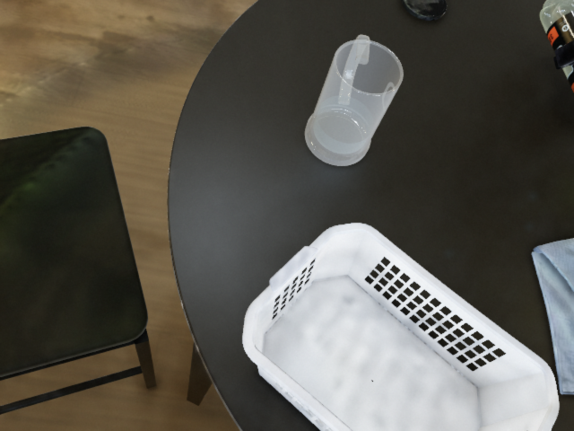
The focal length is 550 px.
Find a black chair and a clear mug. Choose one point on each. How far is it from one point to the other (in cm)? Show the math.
Black chair: at (84, 264), depth ≈ 93.4 cm
Clear mug: at (367, 90), depth ≈ 74.0 cm
Gap across the image ≈ 51.4 cm
Depth gap = 93.4 - 74.0 = 19.4 cm
Total distance = √(gap across the image² + depth gap²) = √(51.4² + 19.4²) = 54.9 cm
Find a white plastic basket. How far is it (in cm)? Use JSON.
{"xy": [409, 382], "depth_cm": 63.9}
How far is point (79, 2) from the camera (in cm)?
178.8
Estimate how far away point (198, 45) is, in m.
1.796
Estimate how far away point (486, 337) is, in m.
0.579
